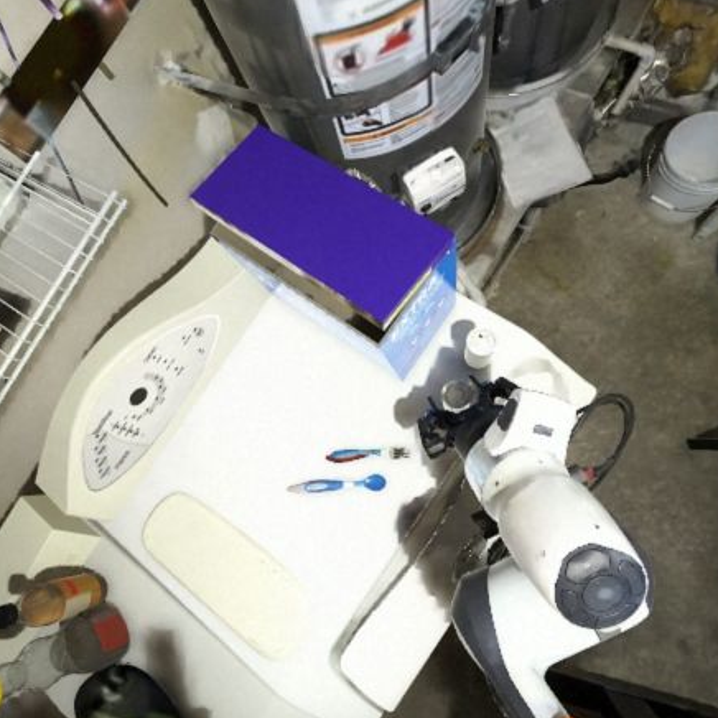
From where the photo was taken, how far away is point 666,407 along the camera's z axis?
1534mm

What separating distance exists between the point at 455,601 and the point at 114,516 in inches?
24.68

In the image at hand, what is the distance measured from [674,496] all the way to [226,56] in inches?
66.83

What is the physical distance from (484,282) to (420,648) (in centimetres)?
129.2

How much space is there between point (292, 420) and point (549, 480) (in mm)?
470

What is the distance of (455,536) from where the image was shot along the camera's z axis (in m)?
0.742

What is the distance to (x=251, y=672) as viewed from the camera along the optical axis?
717 millimetres

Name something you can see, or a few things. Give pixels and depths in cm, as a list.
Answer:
- bottle [76, 643]: 66.2 cm
- blue laundry powder box [335, 259]: 52.3 cm
- cream rounded slab [236, 578]: 73.9 cm

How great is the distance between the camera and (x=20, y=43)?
0.706 metres

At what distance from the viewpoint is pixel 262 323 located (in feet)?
2.764

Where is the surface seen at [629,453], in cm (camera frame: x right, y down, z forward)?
(84.8, 30.0, 152.0)

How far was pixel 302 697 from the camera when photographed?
0.702 meters

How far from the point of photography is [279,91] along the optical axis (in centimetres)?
81.4

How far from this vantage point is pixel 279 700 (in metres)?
0.701

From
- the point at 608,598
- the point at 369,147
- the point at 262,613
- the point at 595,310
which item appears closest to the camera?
the point at 608,598

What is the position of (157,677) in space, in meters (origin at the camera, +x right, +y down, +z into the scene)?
(-0.328, 0.518, 0.735)

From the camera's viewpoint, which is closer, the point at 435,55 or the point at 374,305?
the point at 374,305

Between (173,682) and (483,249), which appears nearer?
(173,682)
